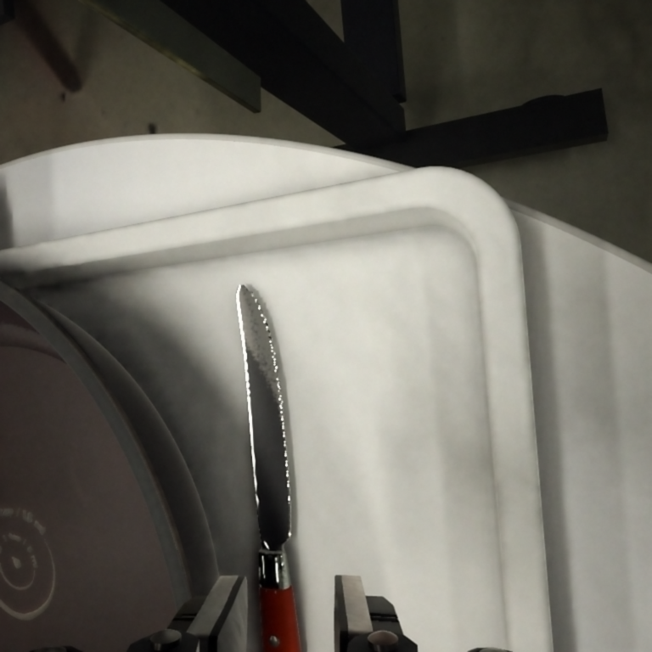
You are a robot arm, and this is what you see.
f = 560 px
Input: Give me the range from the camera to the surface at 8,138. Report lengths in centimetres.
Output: 132.9
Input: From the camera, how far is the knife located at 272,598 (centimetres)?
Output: 22.6
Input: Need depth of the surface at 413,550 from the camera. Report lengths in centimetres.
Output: 21.1
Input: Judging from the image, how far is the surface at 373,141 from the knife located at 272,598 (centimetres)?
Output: 71.0
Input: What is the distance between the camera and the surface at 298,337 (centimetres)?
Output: 22.6
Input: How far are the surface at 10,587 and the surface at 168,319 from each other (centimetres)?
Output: 17.8
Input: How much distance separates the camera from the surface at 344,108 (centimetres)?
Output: 67.5
